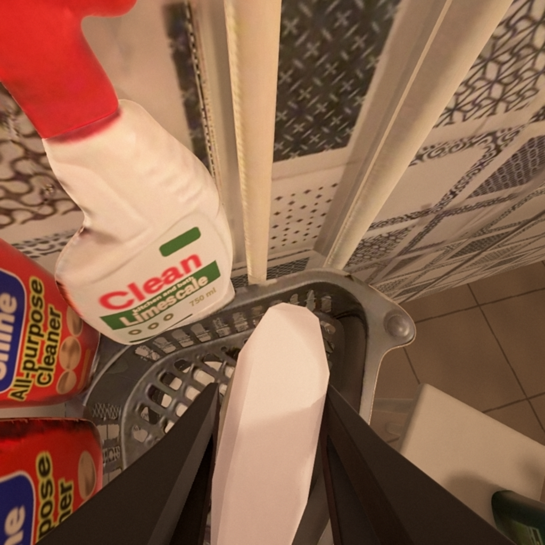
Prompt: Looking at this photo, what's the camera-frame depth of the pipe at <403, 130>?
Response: roughly 19.5 cm

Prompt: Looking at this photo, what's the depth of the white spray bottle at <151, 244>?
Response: roughly 16.0 cm

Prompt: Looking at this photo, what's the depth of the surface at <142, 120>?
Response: roughly 12.4 cm

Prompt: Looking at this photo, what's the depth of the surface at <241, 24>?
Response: roughly 10.7 cm

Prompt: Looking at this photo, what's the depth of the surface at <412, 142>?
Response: roughly 20.0 cm

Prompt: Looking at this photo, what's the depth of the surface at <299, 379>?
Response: roughly 9.6 cm

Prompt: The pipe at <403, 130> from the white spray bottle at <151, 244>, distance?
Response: roughly 15.3 cm

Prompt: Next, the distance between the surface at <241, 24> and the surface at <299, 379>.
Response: roughly 11.1 cm

